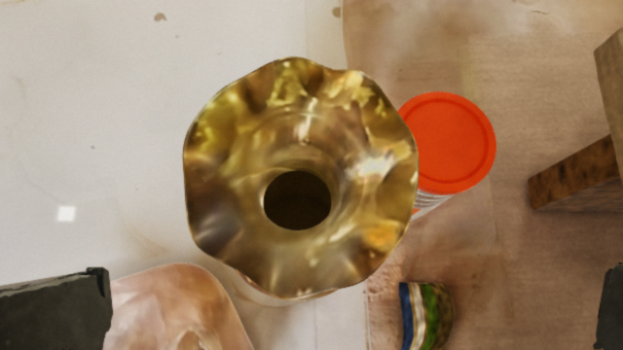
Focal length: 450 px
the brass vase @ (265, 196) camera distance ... 398 mm
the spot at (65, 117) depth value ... 558 mm
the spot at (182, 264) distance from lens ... 473 mm
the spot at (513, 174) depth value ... 549 mm
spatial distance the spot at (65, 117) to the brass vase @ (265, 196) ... 324 mm
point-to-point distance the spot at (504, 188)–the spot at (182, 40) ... 455 mm
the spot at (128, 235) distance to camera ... 519 mm
